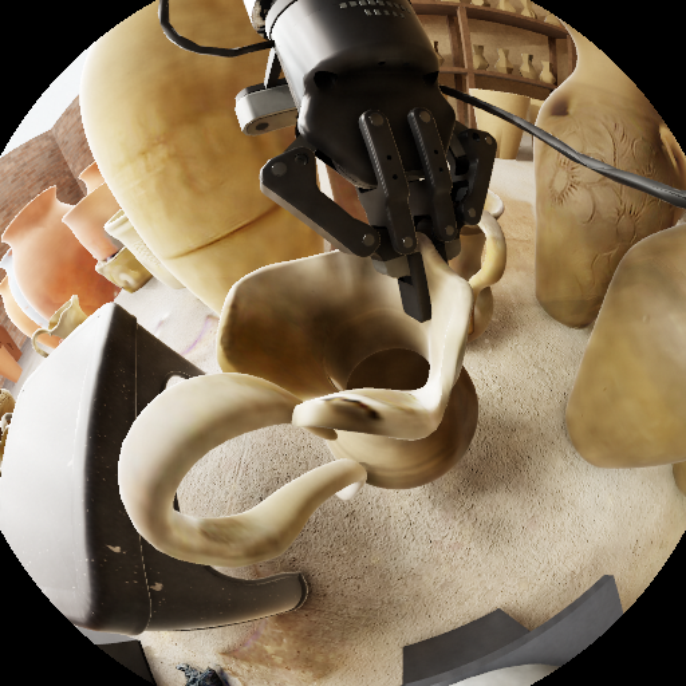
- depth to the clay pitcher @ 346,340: 19.0 centimeters
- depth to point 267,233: 37.6 centimeters
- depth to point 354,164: 9.7 centimeters
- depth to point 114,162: 21.0 centimeters
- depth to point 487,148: 10.4 centimeters
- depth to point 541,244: 36.2 centimeters
